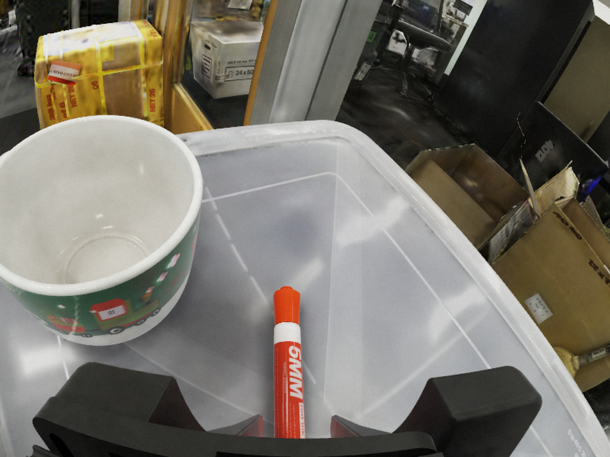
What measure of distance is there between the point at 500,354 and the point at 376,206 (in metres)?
0.188

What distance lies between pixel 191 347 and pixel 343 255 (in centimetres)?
14.3

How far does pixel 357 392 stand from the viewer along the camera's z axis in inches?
7.45

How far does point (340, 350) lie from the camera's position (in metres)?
0.207

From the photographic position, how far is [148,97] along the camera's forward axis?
0.990 metres

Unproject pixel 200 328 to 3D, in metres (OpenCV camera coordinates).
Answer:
(-0.066, 0.064, 0.187)

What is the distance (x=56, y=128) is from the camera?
0.138m

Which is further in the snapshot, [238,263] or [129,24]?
[129,24]

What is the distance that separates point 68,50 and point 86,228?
38.55 inches

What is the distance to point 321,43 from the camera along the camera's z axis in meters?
0.383

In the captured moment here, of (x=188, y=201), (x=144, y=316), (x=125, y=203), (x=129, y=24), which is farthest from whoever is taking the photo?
(x=129, y=24)

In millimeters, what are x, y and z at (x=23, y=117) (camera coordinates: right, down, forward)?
(-1426, -565, 1089)

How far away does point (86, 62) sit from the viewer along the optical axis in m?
0.753

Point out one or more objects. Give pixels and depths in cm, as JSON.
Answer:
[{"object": "white cup", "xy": [72, 259], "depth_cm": 17.4}]

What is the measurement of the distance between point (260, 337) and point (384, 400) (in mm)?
94

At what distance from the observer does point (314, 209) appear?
0.289m

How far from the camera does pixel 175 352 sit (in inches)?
6.72

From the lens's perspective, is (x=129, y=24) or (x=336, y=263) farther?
(x=129, y=24)
